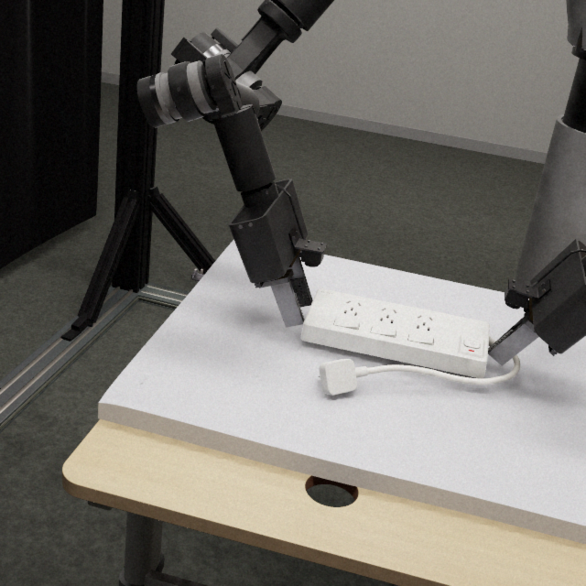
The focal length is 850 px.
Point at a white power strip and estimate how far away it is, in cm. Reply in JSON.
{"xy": [385, 323], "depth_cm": 101.2}
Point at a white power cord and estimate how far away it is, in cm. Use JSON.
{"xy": [334, 382], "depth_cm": 91.3}
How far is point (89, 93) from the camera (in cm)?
258.9
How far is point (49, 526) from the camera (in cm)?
158.3
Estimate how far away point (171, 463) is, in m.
0.817
